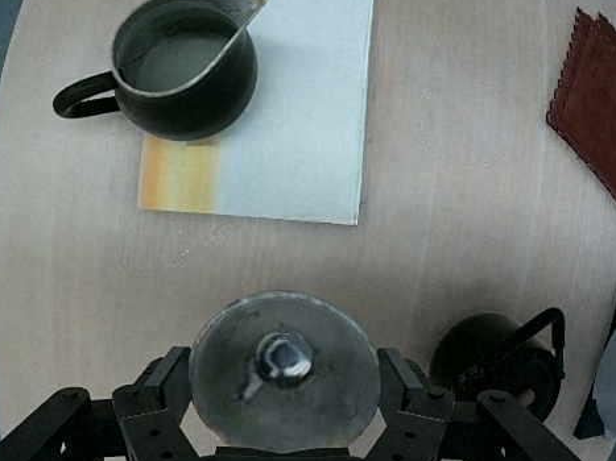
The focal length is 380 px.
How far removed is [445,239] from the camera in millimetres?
265

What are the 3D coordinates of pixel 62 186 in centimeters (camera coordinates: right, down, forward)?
(-17.8, -3.5, 23.6)

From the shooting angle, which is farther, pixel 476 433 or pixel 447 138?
pixel 447 138

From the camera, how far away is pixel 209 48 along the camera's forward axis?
0.752ft

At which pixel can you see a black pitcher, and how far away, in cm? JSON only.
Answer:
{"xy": [190, 52], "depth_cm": 22.8}

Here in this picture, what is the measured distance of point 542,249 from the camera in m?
0.274

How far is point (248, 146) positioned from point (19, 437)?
0.211 meters

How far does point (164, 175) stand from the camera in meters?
0.239

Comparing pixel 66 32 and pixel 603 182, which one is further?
pixel 603 182

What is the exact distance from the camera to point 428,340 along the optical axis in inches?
10.65

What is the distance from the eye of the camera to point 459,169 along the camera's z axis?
26.1cm

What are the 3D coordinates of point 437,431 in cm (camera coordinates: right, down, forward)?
(3.0, 4.4, 7.3)

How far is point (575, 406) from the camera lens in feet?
0.969

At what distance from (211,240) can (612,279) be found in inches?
14.46

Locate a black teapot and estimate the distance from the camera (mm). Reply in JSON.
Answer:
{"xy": [491, 337], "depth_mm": 227}

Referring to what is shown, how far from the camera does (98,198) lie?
0.786 ft

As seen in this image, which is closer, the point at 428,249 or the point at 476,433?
the point at 476,433

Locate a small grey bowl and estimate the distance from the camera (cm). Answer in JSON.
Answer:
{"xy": [286, 399], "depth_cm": 15.3}

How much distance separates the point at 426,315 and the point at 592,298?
182 millimetres

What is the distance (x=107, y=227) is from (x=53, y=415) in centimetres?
19.0
